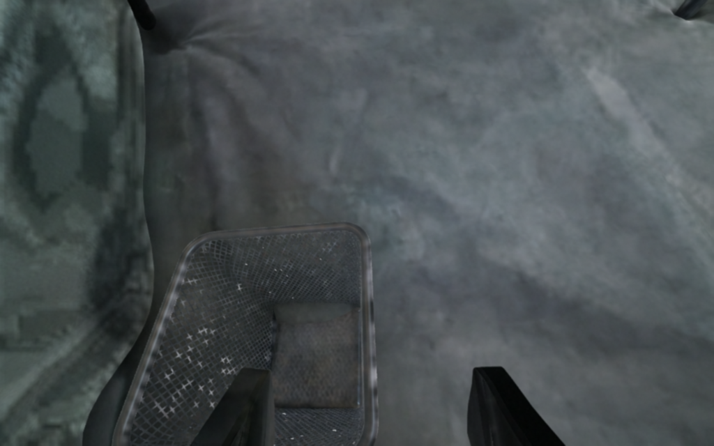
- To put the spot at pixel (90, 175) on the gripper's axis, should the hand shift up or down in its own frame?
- It's up in the gripper's frame.
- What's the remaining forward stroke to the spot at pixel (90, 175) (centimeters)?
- 10.6 centimetres.
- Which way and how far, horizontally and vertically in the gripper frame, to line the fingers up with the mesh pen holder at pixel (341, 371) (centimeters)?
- Shift 1.5 centimetres left and 7.6 centimetres down.
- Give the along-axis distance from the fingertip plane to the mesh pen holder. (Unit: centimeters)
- 11.4 centimetres from the fingertips.
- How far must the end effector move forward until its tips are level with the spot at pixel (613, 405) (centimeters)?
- 8.3 centimetres from the fingertips.
